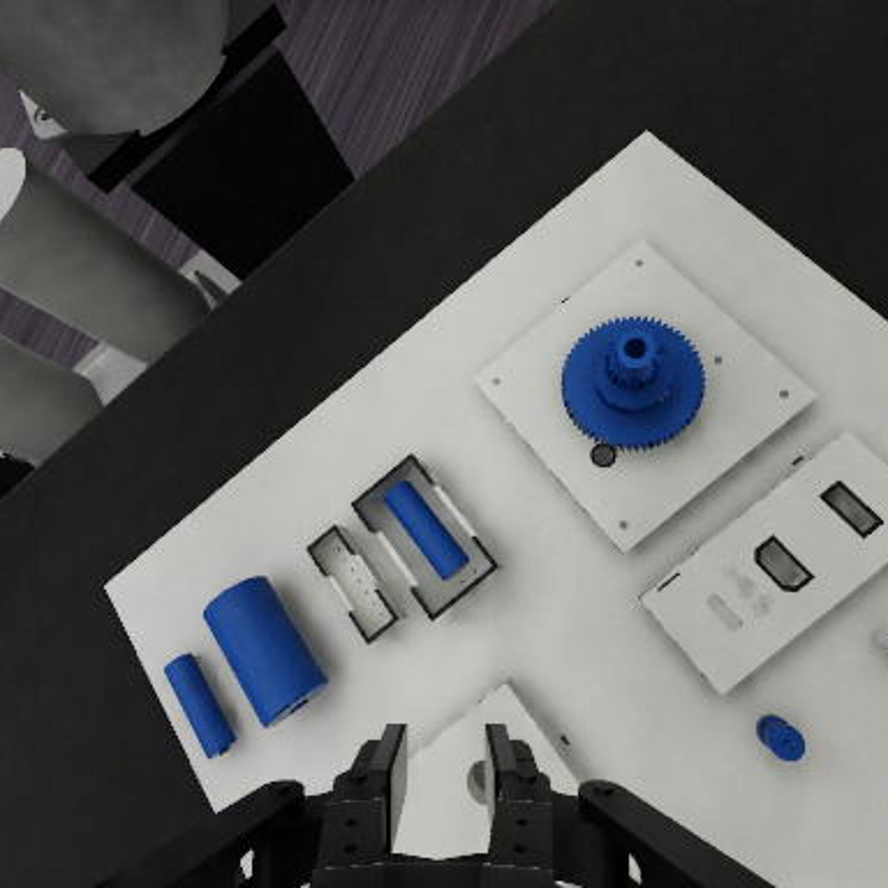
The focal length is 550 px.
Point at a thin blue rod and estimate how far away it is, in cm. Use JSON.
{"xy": [211, 734], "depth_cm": 25.6}
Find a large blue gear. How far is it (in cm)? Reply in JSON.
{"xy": [662, 419], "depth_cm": 23.7}
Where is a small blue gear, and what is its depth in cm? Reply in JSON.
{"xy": [630, 348], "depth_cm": 22.3}
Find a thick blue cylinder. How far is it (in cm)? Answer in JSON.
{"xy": [262, 623], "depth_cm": 24.7}
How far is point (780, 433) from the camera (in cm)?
24.3
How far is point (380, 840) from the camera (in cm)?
10.5
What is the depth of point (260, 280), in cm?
33.2
